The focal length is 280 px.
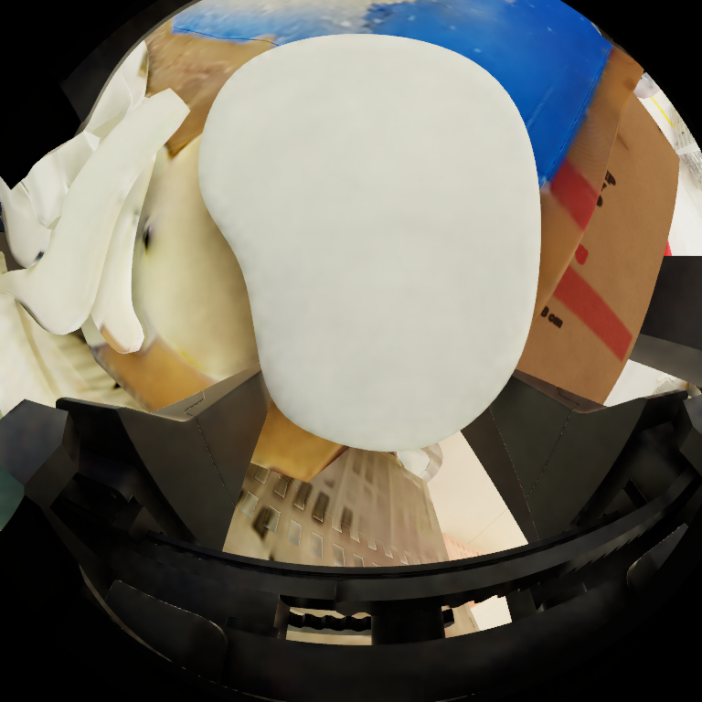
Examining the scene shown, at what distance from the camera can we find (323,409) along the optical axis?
85mm

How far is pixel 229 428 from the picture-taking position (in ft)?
0.250

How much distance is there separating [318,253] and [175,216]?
0.280 ft

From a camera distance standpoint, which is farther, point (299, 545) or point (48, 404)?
point (299, 545)

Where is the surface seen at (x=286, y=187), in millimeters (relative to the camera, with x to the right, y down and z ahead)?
(-19, -47, 71)

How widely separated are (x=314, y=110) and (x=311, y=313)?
0.065 metres

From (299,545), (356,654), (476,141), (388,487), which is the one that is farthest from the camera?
(388,487)

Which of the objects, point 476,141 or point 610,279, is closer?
point 476,141

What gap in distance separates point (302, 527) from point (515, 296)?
0.203m

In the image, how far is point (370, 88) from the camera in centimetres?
6.2

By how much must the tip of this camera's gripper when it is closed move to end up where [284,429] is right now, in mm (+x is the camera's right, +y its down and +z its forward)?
(-42, 26, 12)

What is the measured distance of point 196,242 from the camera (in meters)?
0.106

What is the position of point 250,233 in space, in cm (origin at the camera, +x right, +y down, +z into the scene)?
(-2.9, -3.4, 7.4)

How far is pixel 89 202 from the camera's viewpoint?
2.58 inches

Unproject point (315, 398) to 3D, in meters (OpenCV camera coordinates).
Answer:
(-0.011, 0.014, 0.084)

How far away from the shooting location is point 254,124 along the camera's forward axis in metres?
0.066

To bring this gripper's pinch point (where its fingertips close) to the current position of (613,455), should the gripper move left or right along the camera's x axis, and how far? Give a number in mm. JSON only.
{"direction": "right", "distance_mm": 48}

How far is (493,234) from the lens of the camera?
71 mm

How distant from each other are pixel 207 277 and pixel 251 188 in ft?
0.175

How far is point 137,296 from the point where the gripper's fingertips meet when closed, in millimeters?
124

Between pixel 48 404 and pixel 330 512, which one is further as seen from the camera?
pixel 330 512

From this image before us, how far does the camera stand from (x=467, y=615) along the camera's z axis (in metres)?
0.159

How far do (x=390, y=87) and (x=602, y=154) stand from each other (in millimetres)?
132

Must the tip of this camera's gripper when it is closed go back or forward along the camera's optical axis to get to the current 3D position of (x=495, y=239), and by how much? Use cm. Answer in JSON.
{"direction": "back", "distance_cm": 4.0}

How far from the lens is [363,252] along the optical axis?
0.075 m

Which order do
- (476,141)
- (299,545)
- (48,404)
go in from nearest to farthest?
(476,141), (48,404), (299,545)

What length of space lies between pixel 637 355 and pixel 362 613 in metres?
0.553
